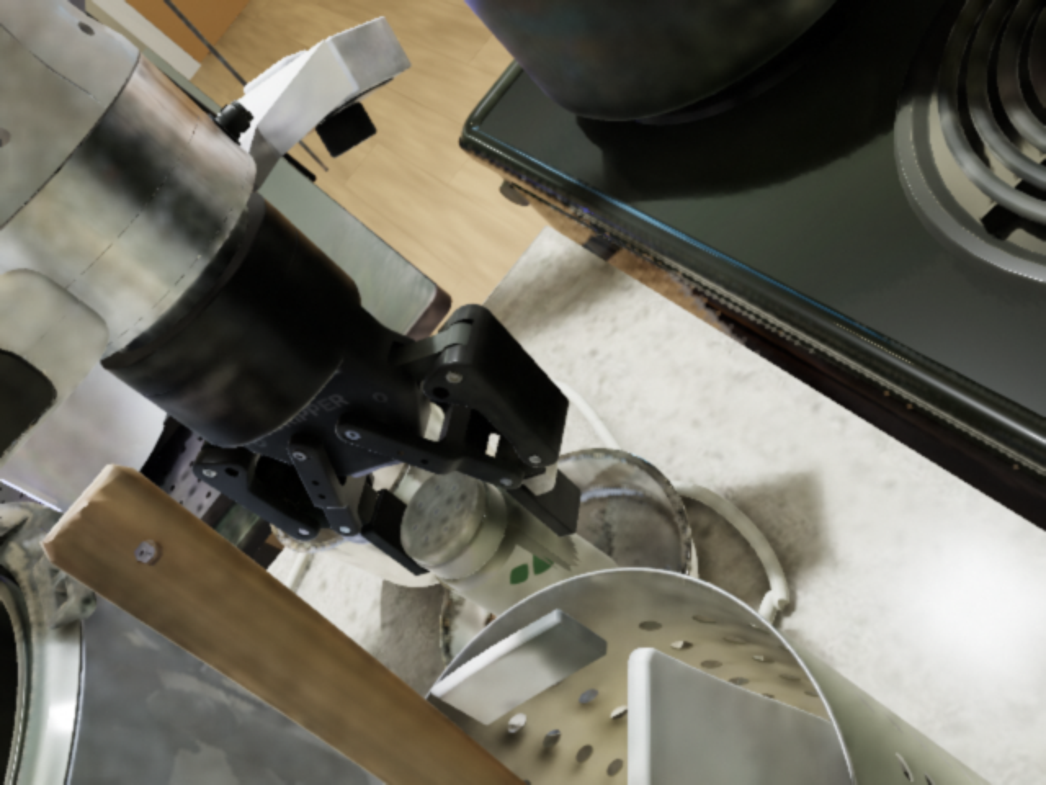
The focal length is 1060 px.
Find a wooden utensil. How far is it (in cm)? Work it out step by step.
Location: (342, 687)
Opposite edges: (258, 696), (321, 614)
Size in pixels = √((321 − 258)² + (696 − 614)²) = 103 px
True size ≈ 2.2 cm
Distance = focal length × true size / size in pixels = 1060 × 2.2 / 103 = 22.6 cm
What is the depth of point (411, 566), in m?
0.443
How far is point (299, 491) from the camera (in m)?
0.443
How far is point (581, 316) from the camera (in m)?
0.581
